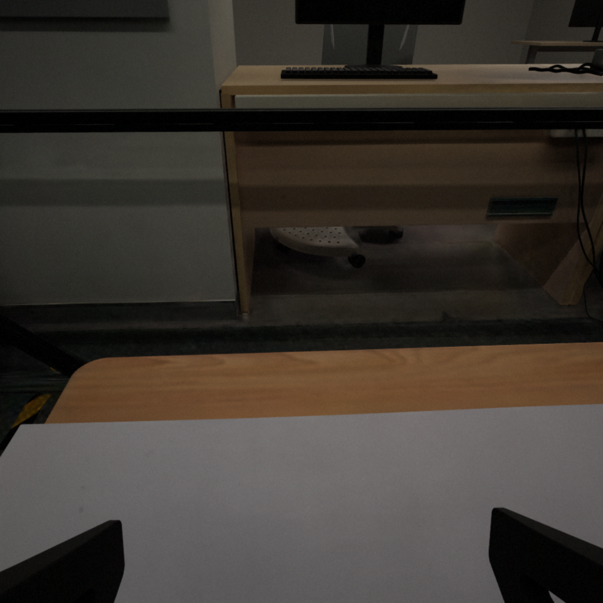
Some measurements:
fingertip distance (point column 433, row 454):
7.9 inches
tool-frame planar fingertip move to point column 4, row 563:
Left 6.1 inches / down 3.8 inches
camera depth of point column 4, row 563:
8.8 inches
point column 463, row 507 horizontal side vs hand:
Right
forward reach from the fingertips to point column 463, row 507:
5.3 inches
